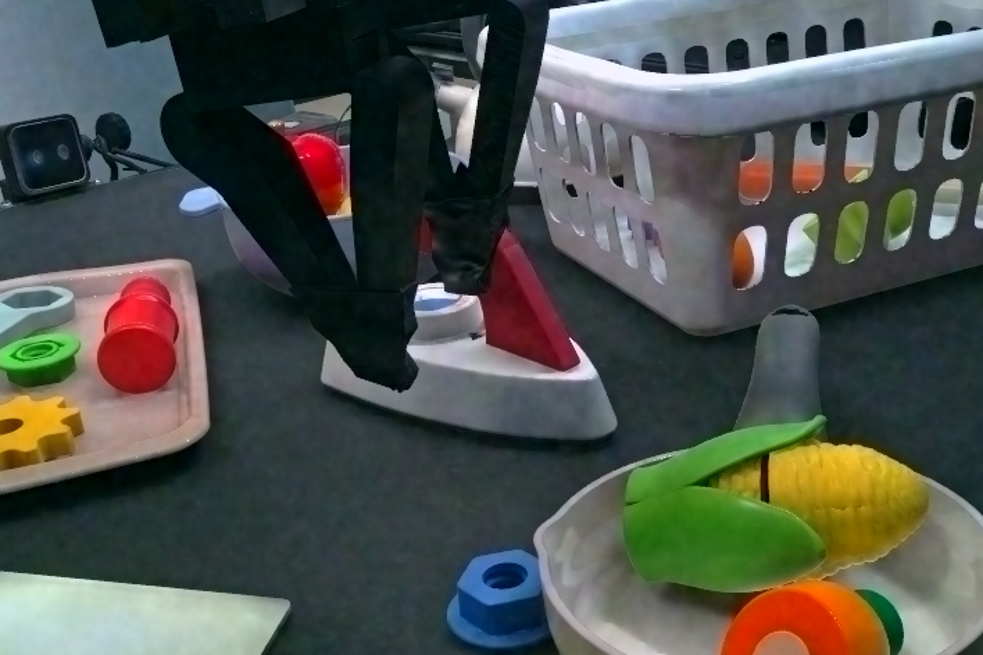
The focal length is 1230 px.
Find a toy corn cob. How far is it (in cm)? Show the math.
Pixel: (724, 529)
Opposite edges: (623, 527), (827, 554)
Size in the image = sqrt((827 - 623)^2 + (554 - 527)^2) = 206 px
Real size: about 5.7 cm
Distance = focal length * real size / size in the image = 1230 * 5.7 / 206 = 34.0 cm
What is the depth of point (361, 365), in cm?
28.7
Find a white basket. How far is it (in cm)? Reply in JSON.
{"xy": [696, 131], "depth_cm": 44.4}
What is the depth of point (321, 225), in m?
0.27
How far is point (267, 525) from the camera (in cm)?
40.4
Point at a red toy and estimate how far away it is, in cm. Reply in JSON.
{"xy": [152, 333], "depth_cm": 49.0}
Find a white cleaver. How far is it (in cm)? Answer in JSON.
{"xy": [96, 625], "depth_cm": 35.3}
